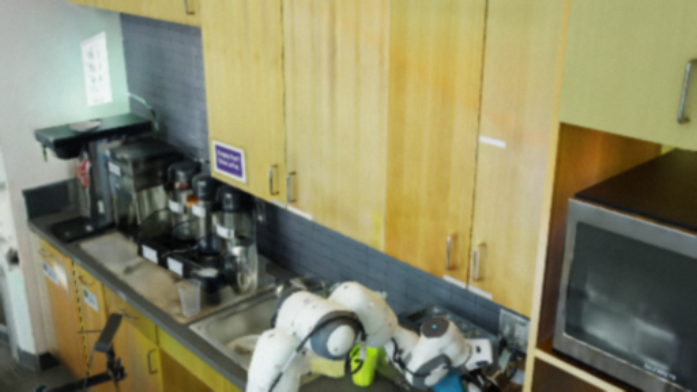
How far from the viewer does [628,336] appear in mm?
1376

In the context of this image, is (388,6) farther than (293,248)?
No

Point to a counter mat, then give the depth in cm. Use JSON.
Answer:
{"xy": [106, 248], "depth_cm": 324.6}

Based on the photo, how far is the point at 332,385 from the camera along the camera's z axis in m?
2.300

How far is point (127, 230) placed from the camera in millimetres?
3364

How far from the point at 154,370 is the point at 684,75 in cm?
232.7

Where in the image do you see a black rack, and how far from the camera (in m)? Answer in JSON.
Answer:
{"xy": [158, 251], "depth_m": 3.056}

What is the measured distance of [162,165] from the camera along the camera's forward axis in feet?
10.532

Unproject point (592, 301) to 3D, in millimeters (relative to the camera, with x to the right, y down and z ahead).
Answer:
(475, 205, 1415)

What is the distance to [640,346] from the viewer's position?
1362 millimetres

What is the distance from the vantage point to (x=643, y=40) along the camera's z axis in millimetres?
1220

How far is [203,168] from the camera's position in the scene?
337.2cm

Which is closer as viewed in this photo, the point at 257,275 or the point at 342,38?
the point at 342,38

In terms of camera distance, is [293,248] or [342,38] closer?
[342,38]

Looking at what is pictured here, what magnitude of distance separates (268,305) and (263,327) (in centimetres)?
8.9

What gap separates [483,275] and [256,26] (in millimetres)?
1078

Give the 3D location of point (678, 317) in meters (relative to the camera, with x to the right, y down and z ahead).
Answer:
(0.586, 0.216, 1.292)

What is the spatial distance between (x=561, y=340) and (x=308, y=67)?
1112 millimetres

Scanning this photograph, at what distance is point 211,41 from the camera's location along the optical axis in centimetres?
252.3

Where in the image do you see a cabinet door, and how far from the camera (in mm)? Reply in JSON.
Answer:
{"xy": [452, 67], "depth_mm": 1767}
